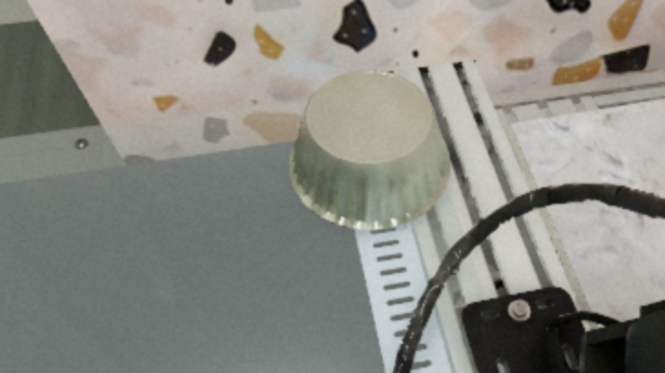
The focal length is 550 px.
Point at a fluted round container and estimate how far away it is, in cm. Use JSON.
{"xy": [350, 175], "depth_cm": 34.3}
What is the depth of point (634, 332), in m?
0.210
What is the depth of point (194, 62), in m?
0.409
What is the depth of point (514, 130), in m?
0.424
